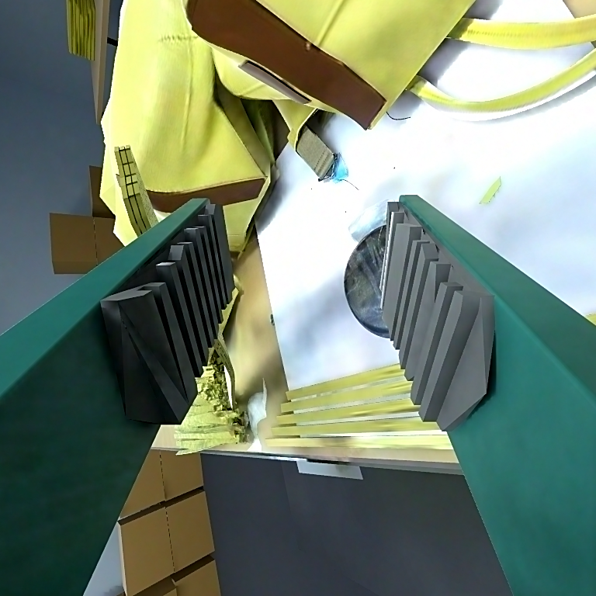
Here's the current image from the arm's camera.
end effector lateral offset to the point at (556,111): 0.180 metres right
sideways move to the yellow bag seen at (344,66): 0.028 metres right
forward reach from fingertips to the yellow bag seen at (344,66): 0.237 metres
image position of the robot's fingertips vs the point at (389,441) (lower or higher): Higher
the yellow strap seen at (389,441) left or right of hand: Right
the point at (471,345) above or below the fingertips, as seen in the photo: Below
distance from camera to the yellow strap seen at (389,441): 0.360 metres
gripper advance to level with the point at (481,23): 0.256 metres
